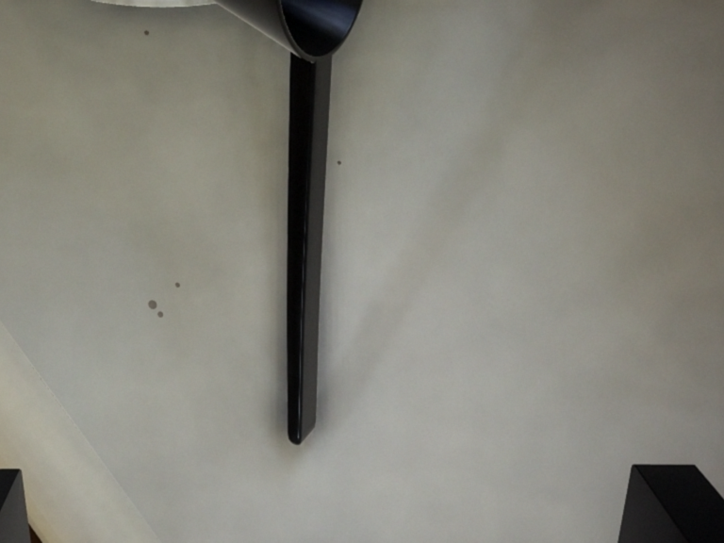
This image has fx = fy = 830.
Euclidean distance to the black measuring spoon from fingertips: 8.4 cm.
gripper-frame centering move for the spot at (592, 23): Right by 6.6 cm / up by 5.2 cm.
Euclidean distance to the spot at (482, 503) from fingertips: 8.4 cm.
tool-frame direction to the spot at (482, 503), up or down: Down.
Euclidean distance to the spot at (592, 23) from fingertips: 13.4 cm.
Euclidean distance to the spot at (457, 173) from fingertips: 9.9 cm.
